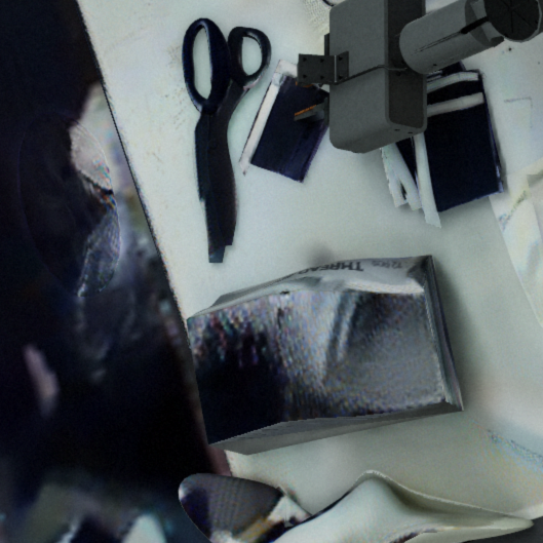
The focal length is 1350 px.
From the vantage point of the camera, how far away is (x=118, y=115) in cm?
136.2

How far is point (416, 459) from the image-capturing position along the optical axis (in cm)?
122.9

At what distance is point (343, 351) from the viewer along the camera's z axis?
1123 mm

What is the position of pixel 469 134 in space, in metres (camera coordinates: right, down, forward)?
(0.184, -0.127, 1.249)

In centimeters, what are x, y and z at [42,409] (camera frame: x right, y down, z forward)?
(-22.7, 13.7, 134.2)

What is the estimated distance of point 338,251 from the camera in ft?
4.202

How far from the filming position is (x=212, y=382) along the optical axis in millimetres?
1128

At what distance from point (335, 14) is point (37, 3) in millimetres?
367

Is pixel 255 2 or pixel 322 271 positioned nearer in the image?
pixel 322 271

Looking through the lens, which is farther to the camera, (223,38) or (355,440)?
(223,38)

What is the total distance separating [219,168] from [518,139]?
0.290 metres

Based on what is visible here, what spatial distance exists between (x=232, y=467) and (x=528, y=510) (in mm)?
276

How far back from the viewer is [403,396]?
111.2cm

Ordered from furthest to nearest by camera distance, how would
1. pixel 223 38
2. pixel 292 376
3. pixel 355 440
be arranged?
pixel 223 38 > pixel 355 440 > pixel 292 376

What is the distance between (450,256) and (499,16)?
0.268 meters

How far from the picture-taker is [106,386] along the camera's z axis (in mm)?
1330

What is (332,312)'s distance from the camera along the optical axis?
3.687ft
